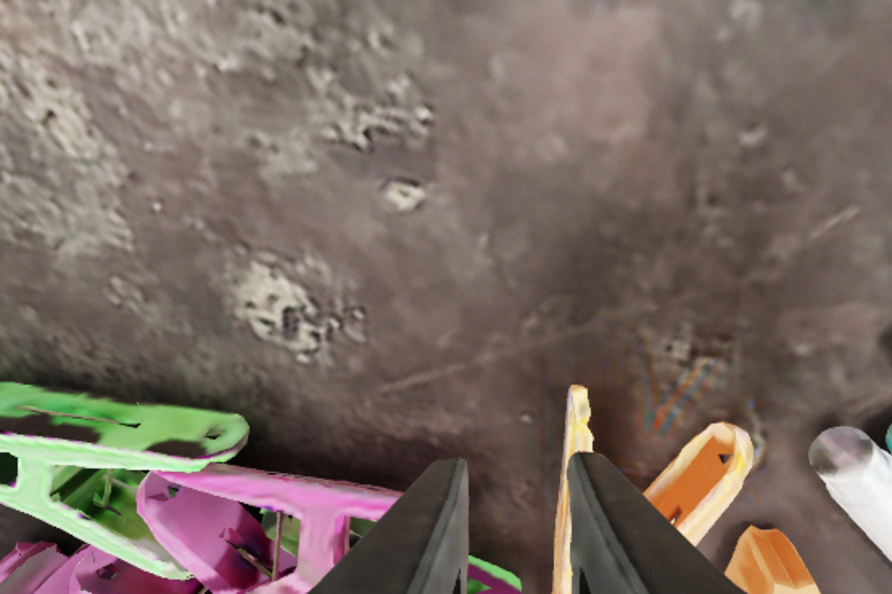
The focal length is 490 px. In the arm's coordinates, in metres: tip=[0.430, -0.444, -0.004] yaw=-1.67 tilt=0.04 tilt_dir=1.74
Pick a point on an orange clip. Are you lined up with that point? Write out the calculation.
Orange clip: pixel (683, 483)
Where the gripper would land: (519, 410)
Gap right in the picture ≈ 0.030 m
Gap up in the picture ≈ -0.012 m
Picture right, in the arm's axes = (cos(yaw), sin(yaw)) = (cos(-1.67), sin(-1.67)) = (-0.099, -0.995)
Picture up, in the arm's axes = (-sin(yaw), cos(yaw)) = (0.995, -0.099)
Move = gap right * picture right + gap up * picture up = 0.030 * (-0.099, -0.995) + (-0.012) * (0.995, -0.099) = (-0.015, -0.029) m
Target = tip + move = (0.430, -0.444) + (-0.015, -0.029) = (0.415, -0.473) m
Length of the move = sqrt((-0.015)^2 + (-0.029)^2) = 0.033 m
Lined up (within 0.02 m)? 0.033 >= 0.02, so no
